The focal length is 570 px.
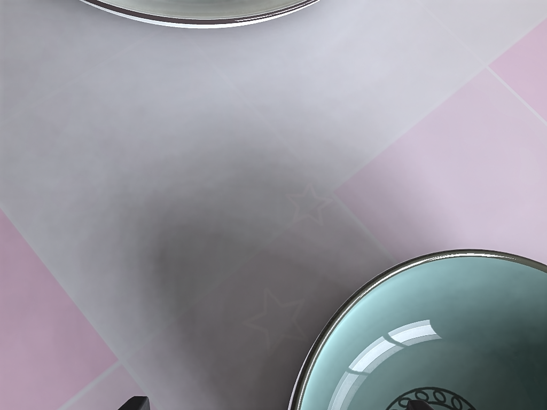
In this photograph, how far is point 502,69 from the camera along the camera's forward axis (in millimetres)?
253

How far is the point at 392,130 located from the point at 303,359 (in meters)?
0.099

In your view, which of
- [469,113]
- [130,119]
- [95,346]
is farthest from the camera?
[469,113]

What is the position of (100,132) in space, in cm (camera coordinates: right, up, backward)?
(-6.5, 2.7, -21.5)

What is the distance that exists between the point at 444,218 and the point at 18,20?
0.185 meters

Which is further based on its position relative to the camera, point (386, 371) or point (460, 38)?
point (460, 38)

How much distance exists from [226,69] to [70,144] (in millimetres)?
68

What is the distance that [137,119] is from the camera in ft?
0.720

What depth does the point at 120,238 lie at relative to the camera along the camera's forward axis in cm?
20.2

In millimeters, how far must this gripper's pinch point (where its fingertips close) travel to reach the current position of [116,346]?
97

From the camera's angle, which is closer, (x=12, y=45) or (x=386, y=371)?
(x=386, y=371)

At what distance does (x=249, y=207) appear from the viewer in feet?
0.700

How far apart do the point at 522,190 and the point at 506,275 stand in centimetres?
7.5

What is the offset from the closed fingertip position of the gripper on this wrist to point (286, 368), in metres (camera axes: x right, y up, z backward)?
(0.004, -0.014, -0.087)

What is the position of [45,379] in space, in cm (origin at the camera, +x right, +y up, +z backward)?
(-7.3, -5.6, -18.3)

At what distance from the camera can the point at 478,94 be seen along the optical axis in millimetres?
246

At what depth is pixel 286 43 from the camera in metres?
0.241

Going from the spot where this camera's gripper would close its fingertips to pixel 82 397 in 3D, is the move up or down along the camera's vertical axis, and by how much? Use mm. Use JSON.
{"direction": "down", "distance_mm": 20}

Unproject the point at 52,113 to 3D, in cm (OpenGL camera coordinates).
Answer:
(-8.3, 3.4, -21.5)

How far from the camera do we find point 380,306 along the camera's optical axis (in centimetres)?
17.8

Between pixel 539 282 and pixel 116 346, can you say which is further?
pixel 116 346

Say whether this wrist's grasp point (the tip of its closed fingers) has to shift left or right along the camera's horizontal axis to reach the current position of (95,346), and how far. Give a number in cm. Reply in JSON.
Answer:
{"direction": "left", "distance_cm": 5.9}

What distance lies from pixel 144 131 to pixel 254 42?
61 mm

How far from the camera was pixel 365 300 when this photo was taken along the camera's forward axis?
15.9cm

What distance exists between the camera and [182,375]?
0.189 m

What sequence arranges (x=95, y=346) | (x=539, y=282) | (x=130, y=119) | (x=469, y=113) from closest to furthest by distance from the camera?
1. (x=539, y=282)
2. (x=95, y=346)
3. (x=130, y=119)
4. (x=469, y=113)

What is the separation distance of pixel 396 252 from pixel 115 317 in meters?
0.104
